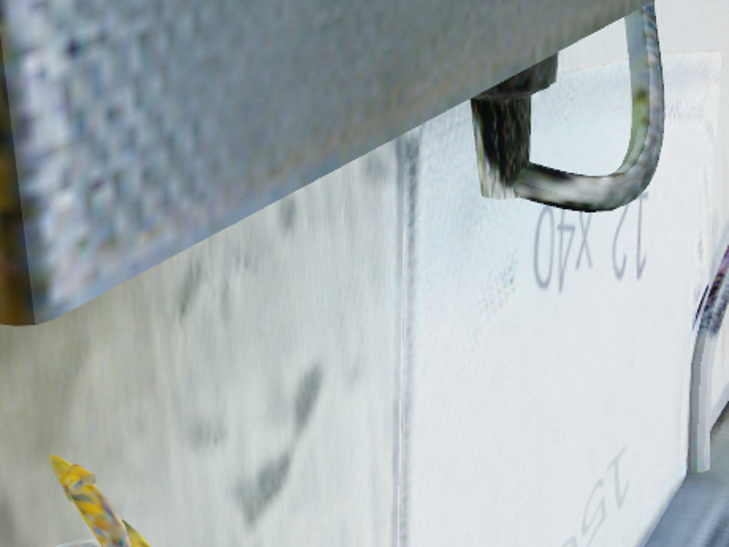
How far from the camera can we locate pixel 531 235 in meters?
0.44

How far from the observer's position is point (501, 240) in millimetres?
419

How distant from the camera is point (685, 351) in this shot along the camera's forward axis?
568mm

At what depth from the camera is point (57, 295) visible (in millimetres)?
135

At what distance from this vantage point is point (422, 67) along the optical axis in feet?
0.57

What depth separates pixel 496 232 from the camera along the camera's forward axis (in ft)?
1.36

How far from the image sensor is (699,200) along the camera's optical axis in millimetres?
566

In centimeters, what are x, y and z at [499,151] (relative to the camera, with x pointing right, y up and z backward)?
(2.2, 2.0, -28.9)

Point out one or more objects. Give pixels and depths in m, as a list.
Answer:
- cable connector (512, 132): 0.288 m

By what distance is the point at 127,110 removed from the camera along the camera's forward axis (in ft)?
0.45
